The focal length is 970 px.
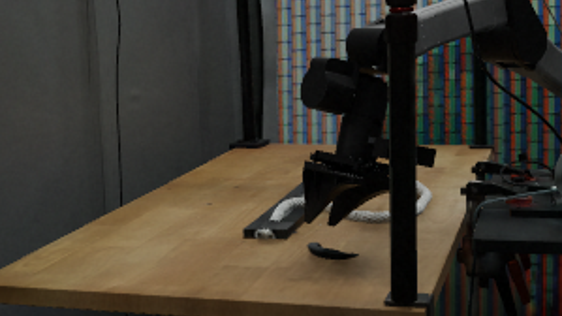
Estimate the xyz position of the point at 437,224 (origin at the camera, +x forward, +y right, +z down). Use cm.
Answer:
(153.1, 24.2, 10.3)

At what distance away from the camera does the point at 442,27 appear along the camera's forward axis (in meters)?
1.36

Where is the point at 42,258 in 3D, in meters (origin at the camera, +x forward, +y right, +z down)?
(1.401, -0.348, 0.147)

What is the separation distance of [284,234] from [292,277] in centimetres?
19.5

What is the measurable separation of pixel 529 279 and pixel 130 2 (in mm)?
1232

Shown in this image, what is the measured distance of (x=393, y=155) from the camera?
43.73 inches

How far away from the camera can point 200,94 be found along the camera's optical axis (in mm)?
2429

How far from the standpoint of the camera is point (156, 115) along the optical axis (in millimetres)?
2208

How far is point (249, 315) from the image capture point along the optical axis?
46.59 inches

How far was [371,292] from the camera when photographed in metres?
1.20

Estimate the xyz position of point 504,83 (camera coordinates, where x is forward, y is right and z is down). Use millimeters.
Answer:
(2486, 562, -187)

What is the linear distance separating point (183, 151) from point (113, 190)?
1.137 feet

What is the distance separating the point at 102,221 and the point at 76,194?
0.28 metres

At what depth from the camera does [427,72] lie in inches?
99.63

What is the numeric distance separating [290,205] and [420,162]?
0.36 metres

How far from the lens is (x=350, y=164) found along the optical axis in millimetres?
1283

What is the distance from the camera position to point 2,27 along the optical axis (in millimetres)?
1649
